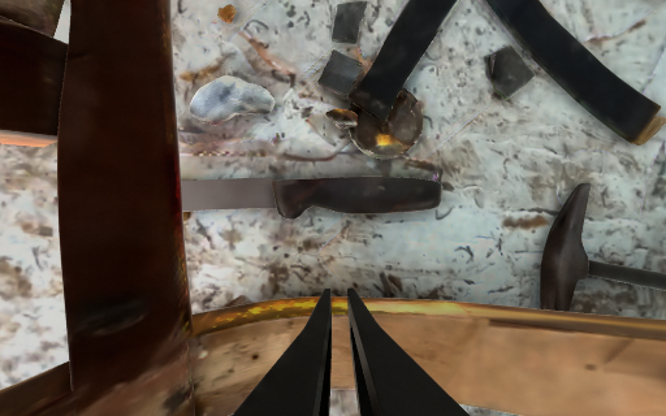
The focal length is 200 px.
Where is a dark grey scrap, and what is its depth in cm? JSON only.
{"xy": [333, 78], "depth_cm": 19.3}
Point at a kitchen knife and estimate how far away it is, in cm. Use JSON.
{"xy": [325, 193], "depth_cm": 17.9}
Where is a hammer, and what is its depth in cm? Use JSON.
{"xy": [559, 255], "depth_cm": 17.7}
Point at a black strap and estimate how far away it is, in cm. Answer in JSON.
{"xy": [519, 22], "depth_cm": 19.1}
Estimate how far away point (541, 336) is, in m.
0.131
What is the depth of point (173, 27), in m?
0.201
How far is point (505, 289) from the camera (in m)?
0.192
